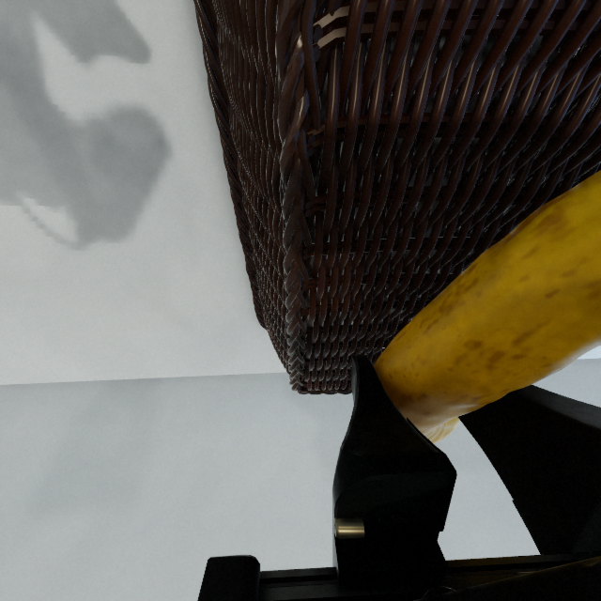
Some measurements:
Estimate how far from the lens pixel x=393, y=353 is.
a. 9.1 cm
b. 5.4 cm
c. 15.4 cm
a
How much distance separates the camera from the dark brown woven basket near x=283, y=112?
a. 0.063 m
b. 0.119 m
a
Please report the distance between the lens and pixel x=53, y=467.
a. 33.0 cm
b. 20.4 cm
a
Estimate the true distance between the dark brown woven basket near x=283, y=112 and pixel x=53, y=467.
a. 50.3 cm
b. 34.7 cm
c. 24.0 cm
a
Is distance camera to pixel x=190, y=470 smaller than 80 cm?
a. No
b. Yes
b
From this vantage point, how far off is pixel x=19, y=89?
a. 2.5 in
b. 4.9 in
b
